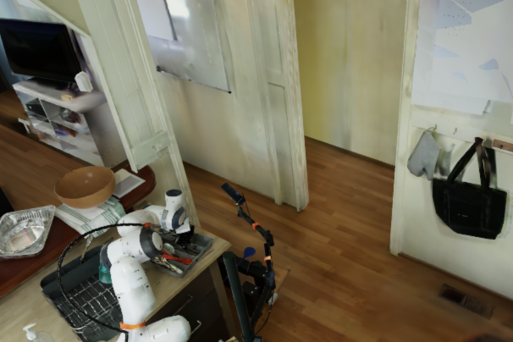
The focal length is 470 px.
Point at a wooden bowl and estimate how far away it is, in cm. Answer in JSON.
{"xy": [78, 190], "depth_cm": 244.2}
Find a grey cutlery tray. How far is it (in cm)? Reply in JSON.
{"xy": [205, 241], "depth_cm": 238.3}
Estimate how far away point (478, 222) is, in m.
2.82
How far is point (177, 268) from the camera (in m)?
2.24
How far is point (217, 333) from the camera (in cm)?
265.5
